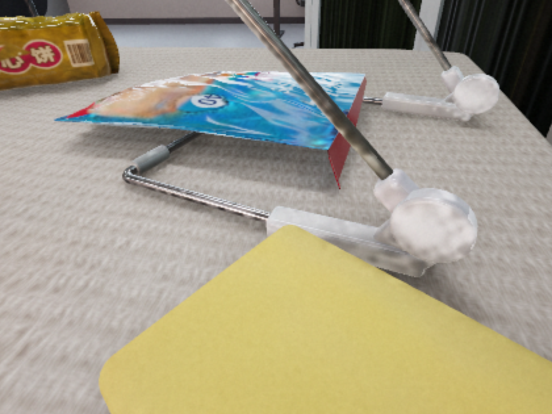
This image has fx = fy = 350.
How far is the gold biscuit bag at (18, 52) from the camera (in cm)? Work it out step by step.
Actual size ≈ 6.5 cm
Opposite edges: (18, 17), (19, 87)
Size in pixels = √((19 - 18)² + (87 - 17)²) = 70 px
Distance from the camera = focal length · actual size / size in pixels = 350 · 6.5 / 70 = 32.5 cm
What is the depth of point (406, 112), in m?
0.255
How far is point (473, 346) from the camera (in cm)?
7.8
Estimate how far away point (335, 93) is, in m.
0.226
